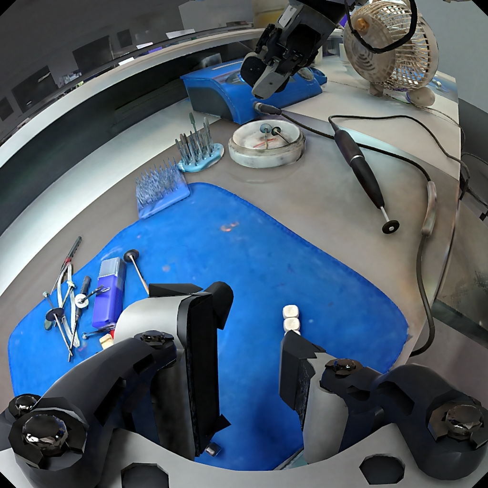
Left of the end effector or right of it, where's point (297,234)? right
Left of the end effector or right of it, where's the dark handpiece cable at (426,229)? right
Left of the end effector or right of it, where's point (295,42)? right
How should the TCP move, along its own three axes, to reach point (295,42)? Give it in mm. 41mm right, 227mm up, 38mm forward
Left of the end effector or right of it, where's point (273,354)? right
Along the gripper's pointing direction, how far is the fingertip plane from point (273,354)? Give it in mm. 33mm
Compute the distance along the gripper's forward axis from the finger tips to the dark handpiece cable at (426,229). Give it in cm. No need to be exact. 5cm
